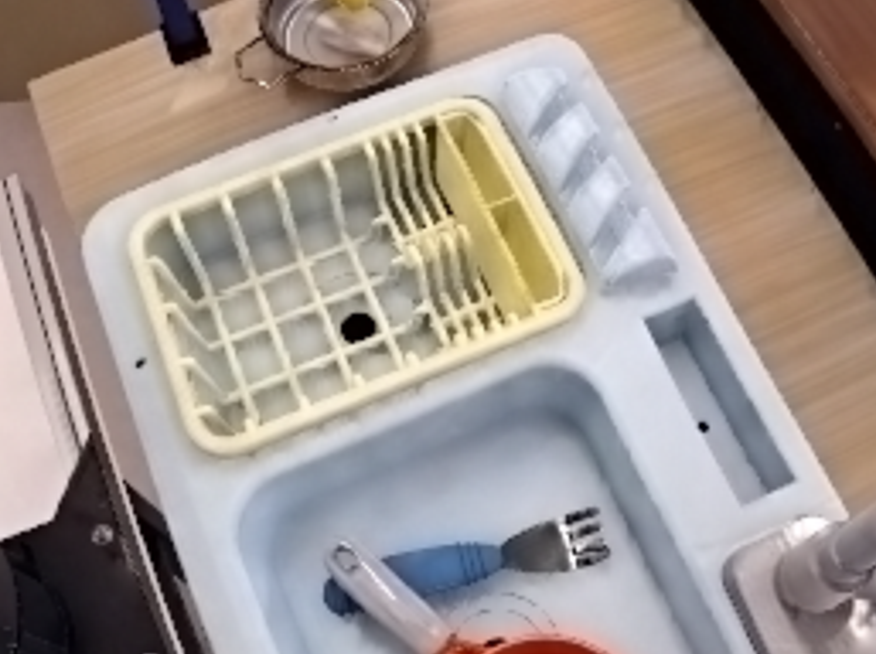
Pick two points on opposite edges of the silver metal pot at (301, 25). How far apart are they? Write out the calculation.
Physical size ≈ 10.1 cm
Edges: (256, 15), (426, 15)
Size in the image = 426 - 256 = 170 px
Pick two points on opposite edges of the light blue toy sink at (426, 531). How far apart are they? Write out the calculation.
Physical size ≈ 26.5 cm
Edges: (201, 625), (773, 387)
Size in the image = sqrt((773 - 201)^2 + (625 - 387)^2) = 620 px
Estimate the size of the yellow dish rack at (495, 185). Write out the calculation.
Physical size ≈ 18.9 cm
Edges: (156, 349), (541, 195)
Size in the image = sqrt((541 - 156)^2 + (349 - 195)^2) = 415 px
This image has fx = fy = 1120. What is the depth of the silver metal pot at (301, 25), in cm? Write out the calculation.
Distance = focal length * physical size / size in the image = 1120 * 10.1 / 170 = 66.5 cm
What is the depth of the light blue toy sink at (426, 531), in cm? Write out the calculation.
Distance = focal length * physical size / size in the image = 1120 * 26.5 / 620 = 47.9 cm
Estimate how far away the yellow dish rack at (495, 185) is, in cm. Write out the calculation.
Distance = focal length * physical size / size in the image = 1120 * 18.9 / 415 = 51.0 cm
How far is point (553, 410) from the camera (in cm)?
52.8
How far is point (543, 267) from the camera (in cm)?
50.8
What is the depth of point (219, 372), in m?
0.547
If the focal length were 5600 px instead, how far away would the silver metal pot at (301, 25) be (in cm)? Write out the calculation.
Distance = focal length * physical size / size in the image = 5600 * 10.1 / 170 = 332.7 cm
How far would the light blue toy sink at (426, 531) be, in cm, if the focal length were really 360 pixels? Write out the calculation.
Distance = focal length * physical size / size in the image = 360 * 26.5 / 620 = 15.4 cm
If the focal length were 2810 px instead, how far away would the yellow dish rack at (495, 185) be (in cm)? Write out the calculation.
Distance = focal length * physical size / size in the image = 2810 * 18.9 / 415 = 128.0 cm
